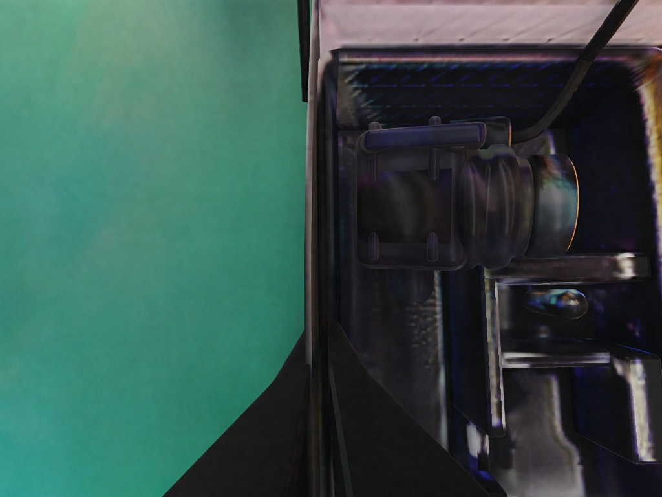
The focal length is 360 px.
**Okay, the black cord located at 523,136 versus the point at 139,415: which one's closer to the camera?**
The black cord located at 523,136.

**Say which is nearer to the lens: the point at 52,134 or the point at 478,83.**
The point at 478,83.

**How far off is the point at 282,389 from the black cord located at 523,136? I need it in m.**
0.104 meters.

**Estimate depth: the point at 282,389. I need it in m.**
0.074 meters.

**depth from camera for the point at 460,78
I need it in m.**
0.117 meters.

**In terms of distance from the camera, does the point at 298,193 exceed the point at 377,170? Write 1 for yes and 0 for no.**
1

